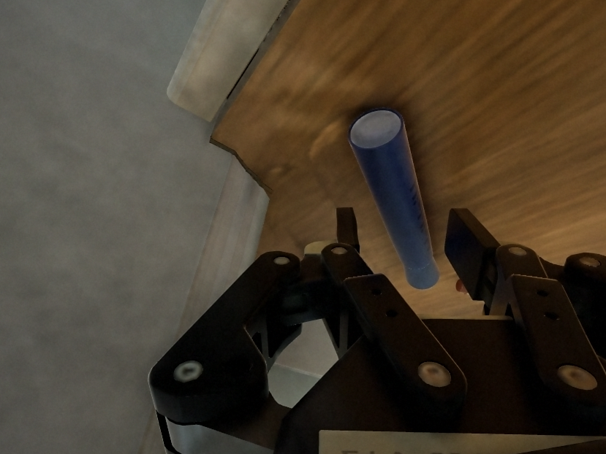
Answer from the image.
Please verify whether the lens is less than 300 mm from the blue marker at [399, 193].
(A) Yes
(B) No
A
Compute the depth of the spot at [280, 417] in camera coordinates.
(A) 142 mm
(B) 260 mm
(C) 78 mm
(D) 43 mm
C
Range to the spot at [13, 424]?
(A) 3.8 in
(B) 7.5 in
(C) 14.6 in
A
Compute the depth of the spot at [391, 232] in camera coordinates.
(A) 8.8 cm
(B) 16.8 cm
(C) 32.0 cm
B
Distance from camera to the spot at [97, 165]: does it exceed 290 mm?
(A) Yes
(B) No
B
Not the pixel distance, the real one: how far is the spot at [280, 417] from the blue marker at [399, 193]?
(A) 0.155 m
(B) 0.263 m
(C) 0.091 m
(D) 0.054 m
C
